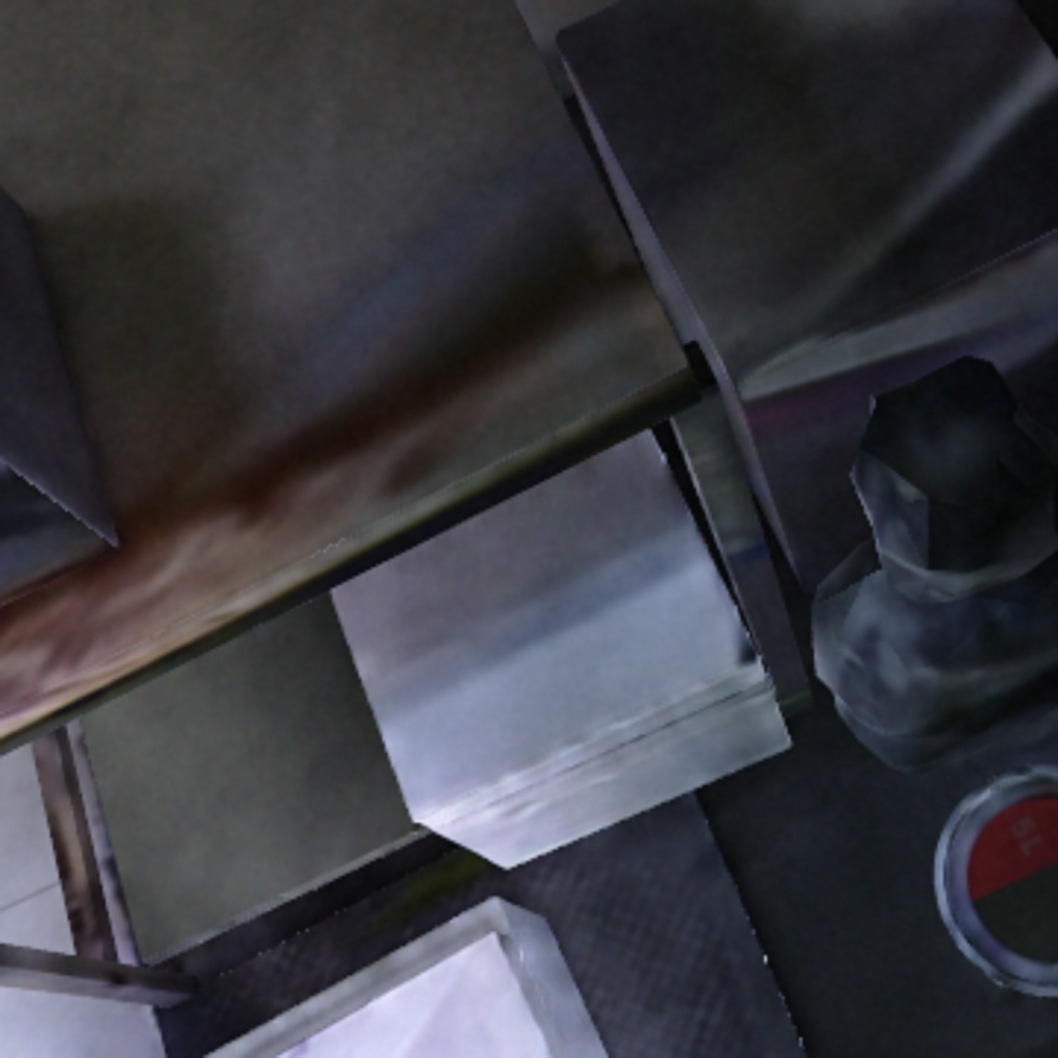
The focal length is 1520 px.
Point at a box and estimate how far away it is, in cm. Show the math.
Location: (553, 803)
Edge pixels: (473, 851), (780, 711)
Size in pixels = sqrt((780 - 473)^2 + (851 - 711)^2) = 337 px
Actual size ≈ 30.7 cm
Depth = focal length * actual size / size in pixels = 1520 * 30.7 / 337 = 138.5 cm
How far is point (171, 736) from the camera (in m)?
1.618
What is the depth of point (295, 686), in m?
1.612
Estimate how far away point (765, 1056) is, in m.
1.546
